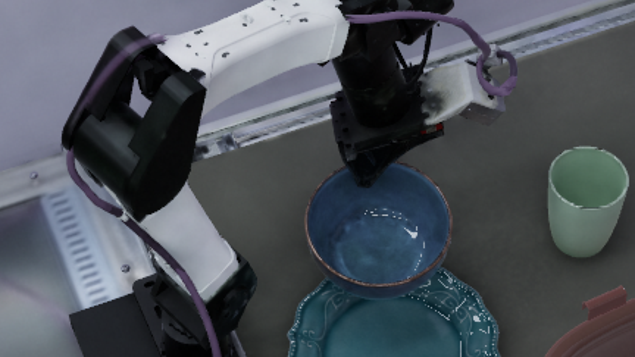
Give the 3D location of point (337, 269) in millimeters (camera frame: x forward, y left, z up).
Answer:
(1957, -19, -89)

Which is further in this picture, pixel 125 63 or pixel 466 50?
pixel 466 50

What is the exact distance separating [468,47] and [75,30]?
483mm

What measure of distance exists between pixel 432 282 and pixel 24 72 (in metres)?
0.465

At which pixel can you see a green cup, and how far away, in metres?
(579, 178), 2.049 metres

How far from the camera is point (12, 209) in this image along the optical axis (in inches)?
82.73

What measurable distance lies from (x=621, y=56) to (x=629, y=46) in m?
0.019

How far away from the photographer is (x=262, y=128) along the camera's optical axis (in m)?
2.176

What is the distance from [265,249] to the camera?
207.2 centimetres

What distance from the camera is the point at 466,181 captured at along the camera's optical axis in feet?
6.956

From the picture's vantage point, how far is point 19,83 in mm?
2056

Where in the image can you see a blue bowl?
(404, 234)

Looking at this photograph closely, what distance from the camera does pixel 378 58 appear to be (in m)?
1.809

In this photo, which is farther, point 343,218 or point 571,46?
point 571,46

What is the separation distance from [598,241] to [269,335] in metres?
0.345

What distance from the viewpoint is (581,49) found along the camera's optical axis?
2.227 meters

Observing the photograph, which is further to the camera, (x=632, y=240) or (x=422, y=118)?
(x=632, y=240)

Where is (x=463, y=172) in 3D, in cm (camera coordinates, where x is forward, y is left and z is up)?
(212.7, -15.5, 0.6)

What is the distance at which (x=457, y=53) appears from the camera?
2.274 metres
